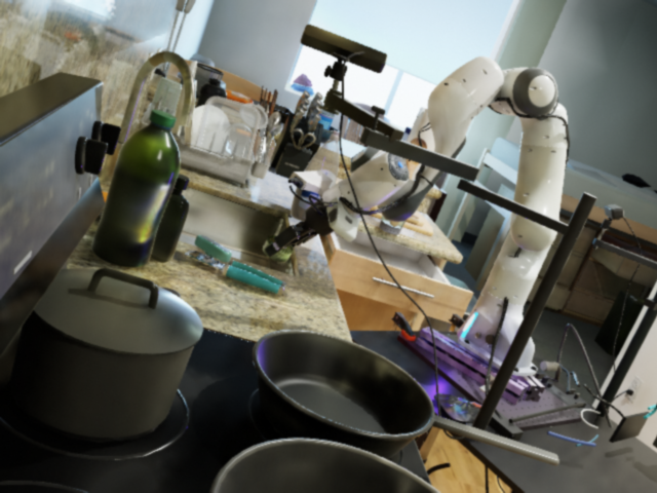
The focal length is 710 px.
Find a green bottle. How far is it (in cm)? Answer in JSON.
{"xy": [133, 206], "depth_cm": 124.9}
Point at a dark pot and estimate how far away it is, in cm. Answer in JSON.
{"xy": [50, 378], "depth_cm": 75.7}
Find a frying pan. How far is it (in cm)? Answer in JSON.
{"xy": [343, 409], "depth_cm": 105.5}
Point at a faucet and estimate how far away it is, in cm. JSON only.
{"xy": [184, 120], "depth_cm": 153.9}
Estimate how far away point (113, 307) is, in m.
0.80
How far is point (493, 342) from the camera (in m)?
1.69
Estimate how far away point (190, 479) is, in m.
0.79
